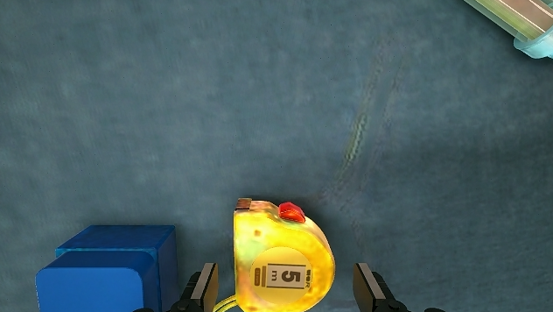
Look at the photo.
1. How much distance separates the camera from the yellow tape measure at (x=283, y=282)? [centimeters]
19.3
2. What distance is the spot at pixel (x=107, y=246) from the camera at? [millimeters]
187
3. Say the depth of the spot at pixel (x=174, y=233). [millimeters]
219
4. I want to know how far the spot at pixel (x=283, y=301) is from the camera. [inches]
7.7
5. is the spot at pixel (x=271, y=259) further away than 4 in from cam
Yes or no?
Yes
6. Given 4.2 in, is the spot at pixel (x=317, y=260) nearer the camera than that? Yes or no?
No
